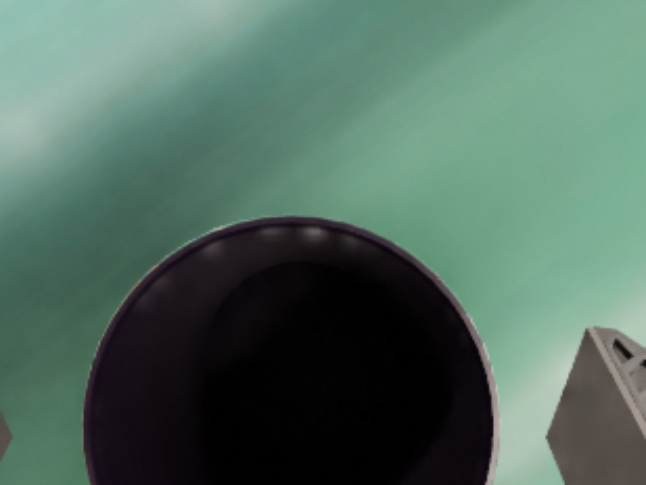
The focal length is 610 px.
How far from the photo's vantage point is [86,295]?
186mm

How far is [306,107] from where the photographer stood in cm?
19.3

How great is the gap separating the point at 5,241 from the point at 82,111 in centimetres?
4.7

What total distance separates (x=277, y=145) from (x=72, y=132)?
2.53 inches

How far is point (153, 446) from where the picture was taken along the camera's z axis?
0.370 ft

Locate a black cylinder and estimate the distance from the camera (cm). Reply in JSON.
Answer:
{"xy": [320, 396], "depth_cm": 17.4}

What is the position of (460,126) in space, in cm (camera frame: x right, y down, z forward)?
(4.3, -3.6, 19.3)

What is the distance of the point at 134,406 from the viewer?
0.351 ft

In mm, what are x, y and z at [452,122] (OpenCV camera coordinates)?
(40, -37, 193)

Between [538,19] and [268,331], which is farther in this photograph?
[538,19]

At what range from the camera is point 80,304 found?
186mm

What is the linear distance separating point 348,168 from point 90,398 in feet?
0.398

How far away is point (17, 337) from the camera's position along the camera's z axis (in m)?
0.185

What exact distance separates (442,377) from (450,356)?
13 mm

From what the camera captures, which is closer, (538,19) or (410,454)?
(410,454)

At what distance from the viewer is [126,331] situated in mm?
92

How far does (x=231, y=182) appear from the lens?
19.0cm

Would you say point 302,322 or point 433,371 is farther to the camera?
point 302,322
